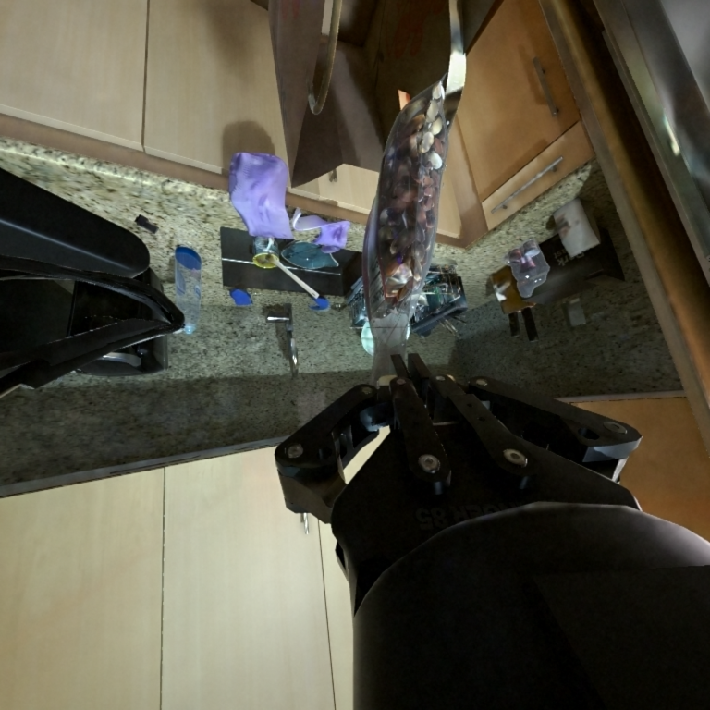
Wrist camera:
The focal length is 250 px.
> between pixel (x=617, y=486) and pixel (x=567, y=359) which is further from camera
Pixel (x=567, y=359)
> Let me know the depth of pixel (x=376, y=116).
About 0.419 m
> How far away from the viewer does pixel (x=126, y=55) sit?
About 0.556 m
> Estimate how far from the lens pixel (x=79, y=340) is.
About 0.085 m
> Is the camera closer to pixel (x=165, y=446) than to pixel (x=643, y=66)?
No
